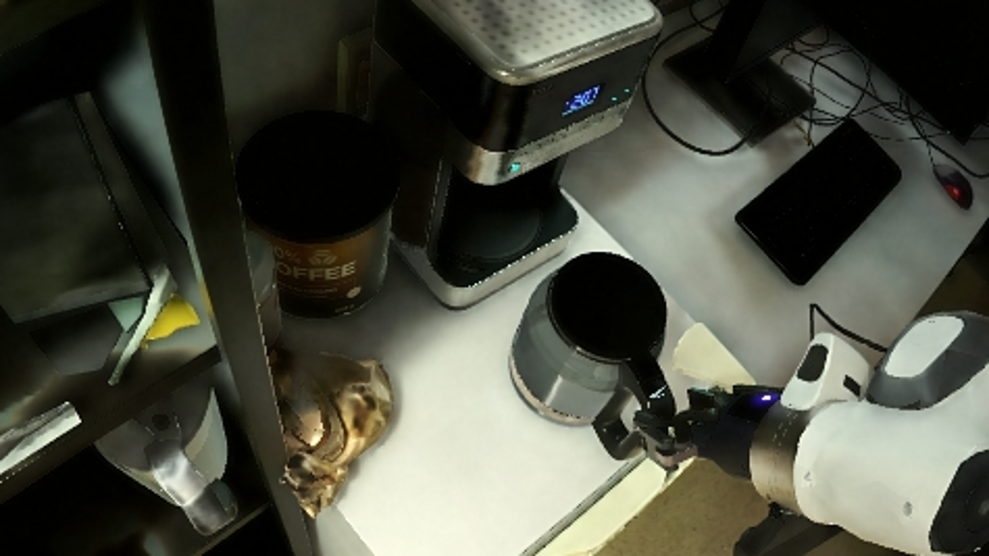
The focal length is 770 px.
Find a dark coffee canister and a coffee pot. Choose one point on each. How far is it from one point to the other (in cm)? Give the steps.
Dark coffee canister: at (311, 219), depth ≈ 71.1 cm
Coffee pot: at (586, 352), depth ≈ 70.7 cm
Gap across the image ≈ 28.9 cm
Depth gap = 71.1 - 70.7 = 0.4 cm
Total distance = sqrt(gap across the image^2 + depth gap^2) = sqrt(28.9^2 + 0.4^2) = 28.9 cm
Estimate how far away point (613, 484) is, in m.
0.816
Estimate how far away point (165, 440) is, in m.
0.612
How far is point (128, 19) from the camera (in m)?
0.361
